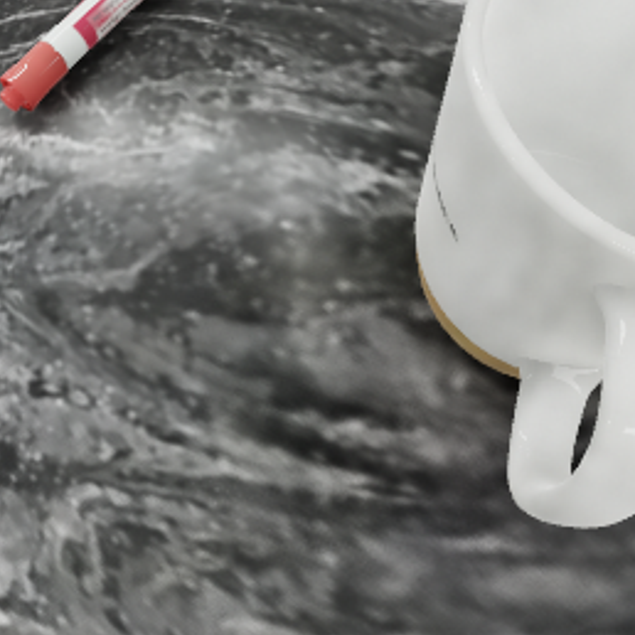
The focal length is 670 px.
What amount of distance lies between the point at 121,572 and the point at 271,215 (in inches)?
5.05

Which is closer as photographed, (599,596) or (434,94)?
(599,596)

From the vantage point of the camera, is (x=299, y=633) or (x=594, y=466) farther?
(x=299, y=633)

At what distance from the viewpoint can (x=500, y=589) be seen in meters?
0.190

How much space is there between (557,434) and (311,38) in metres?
0.179

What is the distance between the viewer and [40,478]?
0.204 metres

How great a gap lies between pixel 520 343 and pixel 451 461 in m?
0.059

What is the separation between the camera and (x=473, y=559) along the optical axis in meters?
0.193

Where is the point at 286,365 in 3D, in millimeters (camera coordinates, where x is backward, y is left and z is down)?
(-212, 10, 15)

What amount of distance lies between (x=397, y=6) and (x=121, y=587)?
240 millimetres

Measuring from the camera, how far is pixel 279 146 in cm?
23.5

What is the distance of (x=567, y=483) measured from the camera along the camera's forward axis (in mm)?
115

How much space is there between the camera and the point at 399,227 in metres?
0.225

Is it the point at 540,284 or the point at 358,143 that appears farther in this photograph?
the point at 358,143

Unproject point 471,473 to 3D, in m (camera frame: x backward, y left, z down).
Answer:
(-0.200, -0.046, 0.049)

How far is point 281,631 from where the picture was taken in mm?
189

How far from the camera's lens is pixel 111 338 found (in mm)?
217
